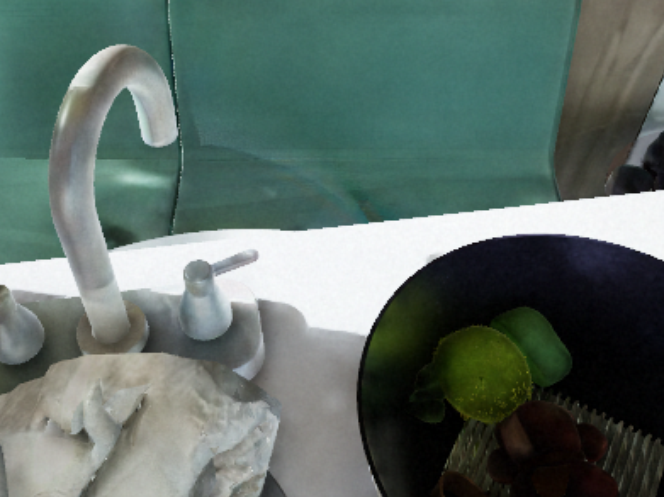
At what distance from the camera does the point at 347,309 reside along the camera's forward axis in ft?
1.416

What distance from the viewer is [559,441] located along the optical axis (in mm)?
313

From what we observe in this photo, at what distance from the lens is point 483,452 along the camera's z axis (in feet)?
1.122

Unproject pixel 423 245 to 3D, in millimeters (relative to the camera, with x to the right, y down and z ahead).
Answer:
(53, -3, 462)

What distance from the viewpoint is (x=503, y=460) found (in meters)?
0.323

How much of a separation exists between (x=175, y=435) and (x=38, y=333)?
0.106m

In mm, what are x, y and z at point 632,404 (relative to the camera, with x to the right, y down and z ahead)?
(134, 70, 366)

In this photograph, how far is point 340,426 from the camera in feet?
1.273

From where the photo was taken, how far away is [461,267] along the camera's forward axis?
349mm

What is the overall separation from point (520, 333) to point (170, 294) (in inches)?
7.25

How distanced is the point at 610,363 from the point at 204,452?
19.1cm

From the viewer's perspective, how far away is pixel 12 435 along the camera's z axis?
1.090 feet

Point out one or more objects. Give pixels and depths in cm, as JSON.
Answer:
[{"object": "dark red toy", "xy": [561, 489], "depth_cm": 29.7}, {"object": "round yellow-green toy", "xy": [491, 358], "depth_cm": 33.7}]

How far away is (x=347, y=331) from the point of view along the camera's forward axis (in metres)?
0.423

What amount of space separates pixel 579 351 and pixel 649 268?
0.177 ft
